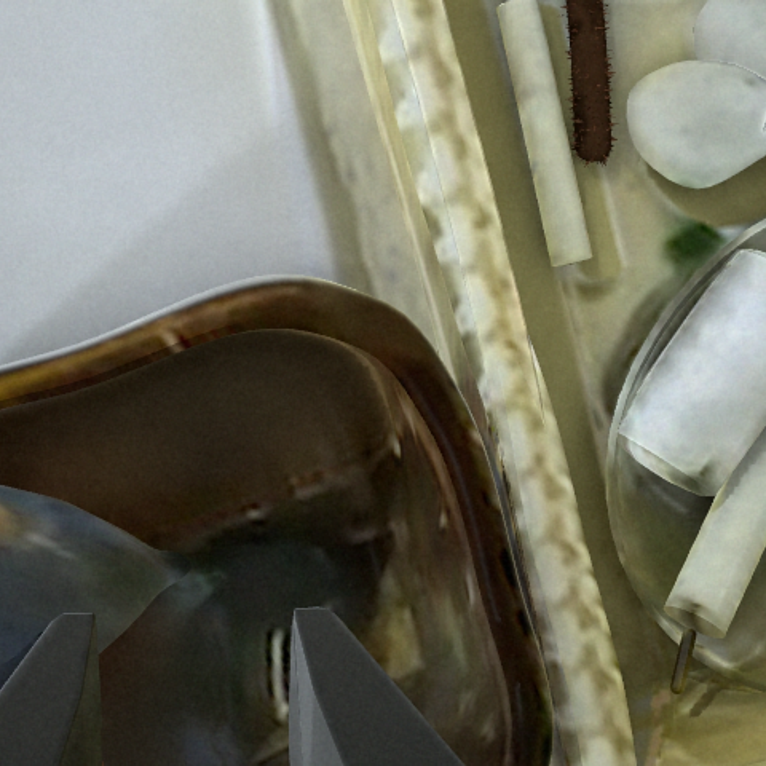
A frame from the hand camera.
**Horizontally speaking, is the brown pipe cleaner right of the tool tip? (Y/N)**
Y

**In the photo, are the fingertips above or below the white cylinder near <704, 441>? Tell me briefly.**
The fingertips appear below the white cylinder near <704, 441> in the photo.

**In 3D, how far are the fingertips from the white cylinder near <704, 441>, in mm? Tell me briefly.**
About 203 millimeters from the white cylinder near <704, 441>.

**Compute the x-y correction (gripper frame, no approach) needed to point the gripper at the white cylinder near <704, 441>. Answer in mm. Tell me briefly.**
Go 106 millimeters right and 79 millimeters down.

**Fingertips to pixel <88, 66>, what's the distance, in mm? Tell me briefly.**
It measures 220 millimeters.

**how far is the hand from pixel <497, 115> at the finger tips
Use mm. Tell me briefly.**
Around 224 millimeters, I'd say.

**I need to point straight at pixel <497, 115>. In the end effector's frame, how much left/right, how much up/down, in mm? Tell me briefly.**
It's 70 millimeters right and 32 millimeters down.

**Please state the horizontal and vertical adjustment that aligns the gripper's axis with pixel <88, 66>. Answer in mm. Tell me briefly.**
Move the gripper 19 millimeters left and 23 millimeters down.

